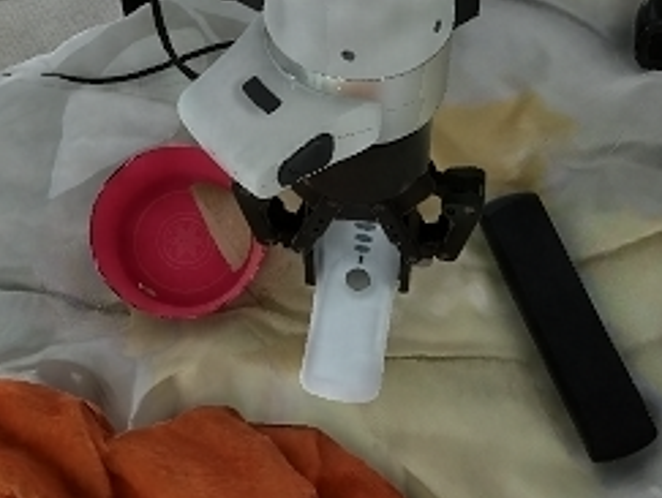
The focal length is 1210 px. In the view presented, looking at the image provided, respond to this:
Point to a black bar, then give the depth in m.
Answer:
[589, 401], 0.809 m

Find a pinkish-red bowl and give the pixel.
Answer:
[156, 194]

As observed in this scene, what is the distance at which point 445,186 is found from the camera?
0.66m

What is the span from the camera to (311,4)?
0.51 m

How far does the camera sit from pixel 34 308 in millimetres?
855

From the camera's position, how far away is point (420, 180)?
0.65 meters

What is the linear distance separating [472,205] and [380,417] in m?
0.20

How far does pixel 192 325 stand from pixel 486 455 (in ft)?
0.72

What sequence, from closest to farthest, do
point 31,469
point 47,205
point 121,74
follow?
1. point 31,469
2. point 47,205
3. point 121,74

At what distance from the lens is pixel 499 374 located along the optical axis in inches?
32.22

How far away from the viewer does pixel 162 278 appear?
87.0 centimetres

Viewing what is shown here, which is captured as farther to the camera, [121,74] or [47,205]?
[121,74]

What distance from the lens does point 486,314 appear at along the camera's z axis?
2.797 ft

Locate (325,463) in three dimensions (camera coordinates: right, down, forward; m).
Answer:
(-0.003, 0.136, 0.764)

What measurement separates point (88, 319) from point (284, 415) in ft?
0.51

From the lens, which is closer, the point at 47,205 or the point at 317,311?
the point at 317,311

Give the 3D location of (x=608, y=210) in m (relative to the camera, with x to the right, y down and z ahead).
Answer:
(0.205, -0.028, 0.887)

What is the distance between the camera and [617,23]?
1012mm

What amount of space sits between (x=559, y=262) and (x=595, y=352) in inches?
2.83
